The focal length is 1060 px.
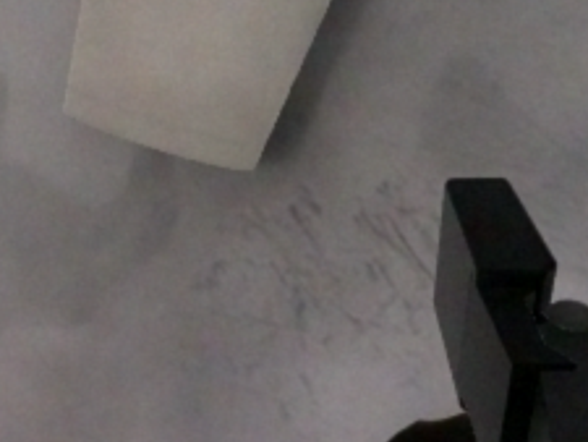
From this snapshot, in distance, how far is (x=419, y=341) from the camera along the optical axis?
252 mm

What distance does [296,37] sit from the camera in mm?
248

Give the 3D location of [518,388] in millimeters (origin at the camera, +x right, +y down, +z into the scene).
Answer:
(19, 14, 94)

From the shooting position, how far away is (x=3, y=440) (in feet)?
0.993

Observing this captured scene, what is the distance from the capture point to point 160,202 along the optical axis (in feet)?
0.955

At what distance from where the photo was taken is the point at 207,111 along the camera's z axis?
0.785ft

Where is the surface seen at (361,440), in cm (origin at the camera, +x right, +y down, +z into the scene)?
(1.6, 5.2, 25.5)

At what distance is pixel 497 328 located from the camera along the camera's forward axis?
9.7 centimetres

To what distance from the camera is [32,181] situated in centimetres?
31.3

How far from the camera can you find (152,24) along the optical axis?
0.233 metres

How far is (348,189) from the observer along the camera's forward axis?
26.6 centimetres

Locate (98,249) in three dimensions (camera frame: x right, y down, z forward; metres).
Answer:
(-0.056, 0.008, 0.298)
